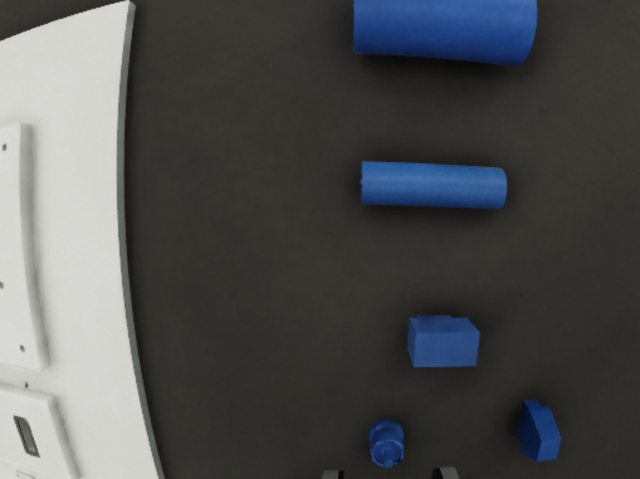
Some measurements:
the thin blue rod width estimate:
1.4 cm.
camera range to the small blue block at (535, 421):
14.4 cm.
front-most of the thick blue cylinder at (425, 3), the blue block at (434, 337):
The thick blue cylinder.
